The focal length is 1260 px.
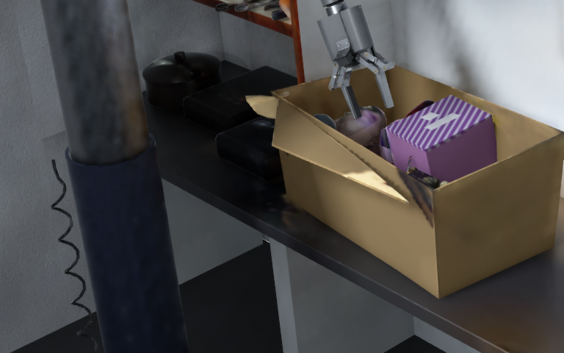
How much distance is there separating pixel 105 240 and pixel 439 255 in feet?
2.217

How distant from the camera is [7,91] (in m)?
3.044

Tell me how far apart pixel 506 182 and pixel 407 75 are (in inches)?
20.24

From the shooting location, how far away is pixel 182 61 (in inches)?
124.96

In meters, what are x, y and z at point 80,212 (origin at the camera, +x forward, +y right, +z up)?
(2.492, -0.399, -0.072)

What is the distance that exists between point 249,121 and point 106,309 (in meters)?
0.590

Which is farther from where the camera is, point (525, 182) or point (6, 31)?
point (6, 31)

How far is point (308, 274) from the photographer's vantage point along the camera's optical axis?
2.859 metres

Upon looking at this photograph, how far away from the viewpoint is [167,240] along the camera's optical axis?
2.553 m

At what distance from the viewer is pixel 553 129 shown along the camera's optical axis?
2298mm

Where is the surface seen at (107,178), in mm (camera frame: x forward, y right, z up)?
(2416, -335, -4)

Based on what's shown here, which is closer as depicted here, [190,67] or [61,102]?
[61,102]

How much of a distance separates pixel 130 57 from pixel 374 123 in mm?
529

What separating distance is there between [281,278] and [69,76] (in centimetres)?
76.9

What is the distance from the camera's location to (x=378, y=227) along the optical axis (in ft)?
7.817

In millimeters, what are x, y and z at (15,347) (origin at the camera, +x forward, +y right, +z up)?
(3288, -695, -446)

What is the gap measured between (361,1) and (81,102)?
695mm

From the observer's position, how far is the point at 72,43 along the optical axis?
230.4 cm

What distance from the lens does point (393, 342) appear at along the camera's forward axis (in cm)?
312.4

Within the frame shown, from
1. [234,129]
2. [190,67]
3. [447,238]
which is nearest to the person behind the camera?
[447,238]

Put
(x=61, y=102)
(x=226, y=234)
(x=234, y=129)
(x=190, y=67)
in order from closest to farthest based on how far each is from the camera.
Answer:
(x=61, y=102) → (x=234, y=129) → (x=190, y=67) → (x=226, y=234)

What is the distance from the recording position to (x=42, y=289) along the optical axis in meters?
3.286

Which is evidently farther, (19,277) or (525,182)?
(19,277)
